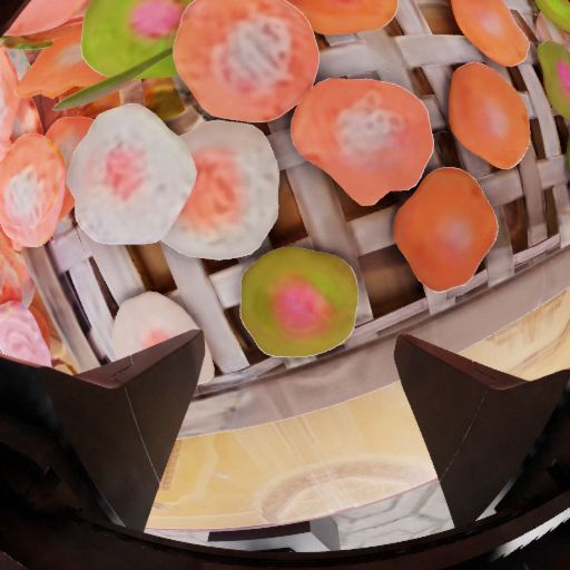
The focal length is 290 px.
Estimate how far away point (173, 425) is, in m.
0.08
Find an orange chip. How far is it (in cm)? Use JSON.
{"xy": [454, 232], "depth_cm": 13.0}
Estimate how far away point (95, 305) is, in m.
0.15
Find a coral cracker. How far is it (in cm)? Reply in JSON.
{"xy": [29, 177], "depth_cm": 10.1}
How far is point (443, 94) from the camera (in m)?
0.12
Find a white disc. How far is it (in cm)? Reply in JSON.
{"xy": [241, 190], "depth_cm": 12.7}
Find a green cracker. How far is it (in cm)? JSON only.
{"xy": [297, 283], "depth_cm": 14.0}
